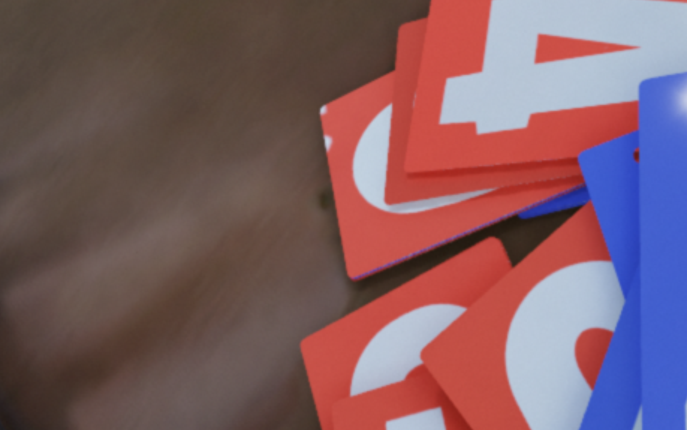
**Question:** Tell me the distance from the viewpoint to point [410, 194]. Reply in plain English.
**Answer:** From the viewpoint of this photo, point [410, 194] is 11.6 inches away.

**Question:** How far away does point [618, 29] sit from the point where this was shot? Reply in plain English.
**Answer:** Measured from the camera, point [618, 29] is 10.9 inches away.

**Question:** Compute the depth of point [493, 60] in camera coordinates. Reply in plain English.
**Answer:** Point [493, 60] is at a depth of 11.7 inches.

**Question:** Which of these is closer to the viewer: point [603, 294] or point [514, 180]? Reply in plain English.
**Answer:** The nearer to the camera, of point [603, 294] and point [514, 180], is point [603, 294].

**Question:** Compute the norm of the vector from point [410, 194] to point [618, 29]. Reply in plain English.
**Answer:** In the real scene, point [410, 194] and point [618, 29] are separated by 3.4 inches, point to point.

